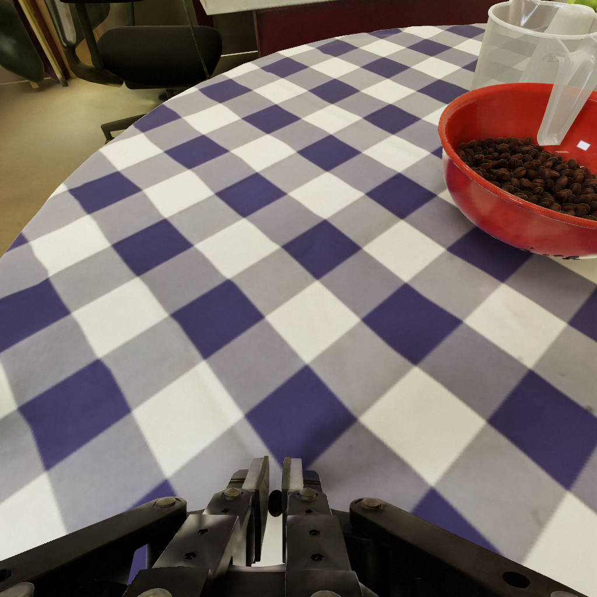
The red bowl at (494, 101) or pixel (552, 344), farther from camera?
The red bowl at (494, 101).
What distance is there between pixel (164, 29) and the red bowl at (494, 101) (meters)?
1.577m.
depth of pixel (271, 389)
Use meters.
0.187m.
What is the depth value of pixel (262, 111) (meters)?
0.362m.
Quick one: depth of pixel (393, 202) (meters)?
0.276m.
